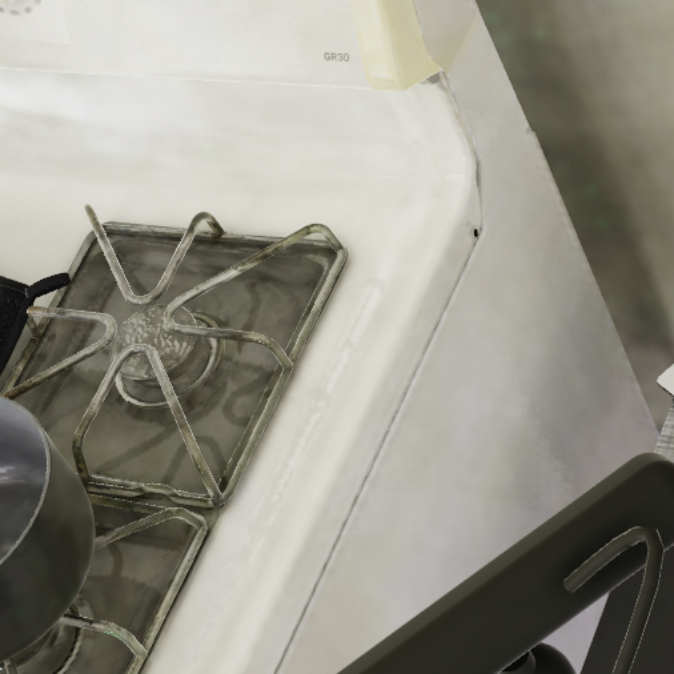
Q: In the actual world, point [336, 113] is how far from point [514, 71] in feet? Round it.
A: Straight line: 1 ft.
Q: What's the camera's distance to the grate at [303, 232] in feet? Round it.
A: 5 ft from the camera.
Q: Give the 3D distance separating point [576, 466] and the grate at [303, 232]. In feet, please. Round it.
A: It's about 1 ft.
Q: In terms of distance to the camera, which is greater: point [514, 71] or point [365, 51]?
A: The more distant is point [514, 71].
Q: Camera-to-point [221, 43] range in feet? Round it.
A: Somewhere near 5 ft.
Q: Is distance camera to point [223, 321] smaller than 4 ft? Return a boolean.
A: false
